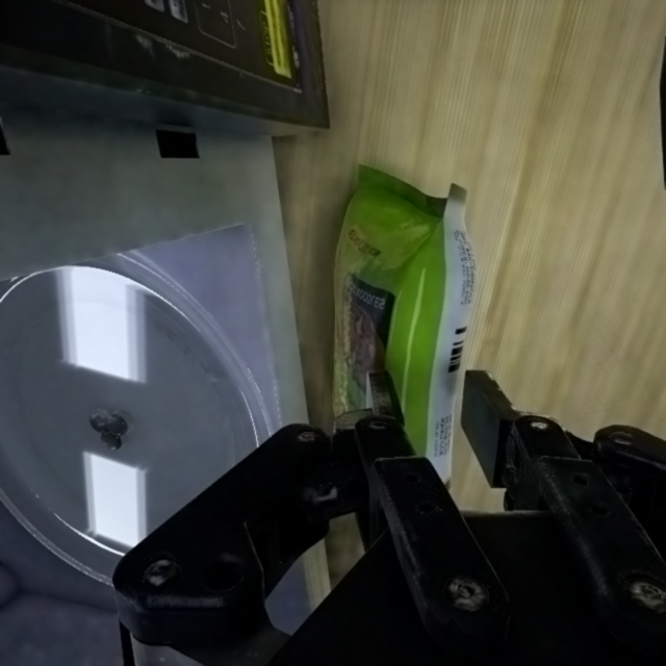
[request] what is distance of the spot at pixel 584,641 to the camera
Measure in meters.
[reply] 0.068 m
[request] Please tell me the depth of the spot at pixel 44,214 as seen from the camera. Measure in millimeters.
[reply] 126 mm
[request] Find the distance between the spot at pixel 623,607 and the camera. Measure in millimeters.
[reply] 66 mm
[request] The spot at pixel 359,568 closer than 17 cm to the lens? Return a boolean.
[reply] true
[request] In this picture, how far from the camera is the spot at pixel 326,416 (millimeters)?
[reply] 310 mm
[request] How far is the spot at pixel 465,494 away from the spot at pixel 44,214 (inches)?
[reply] 10.4 in
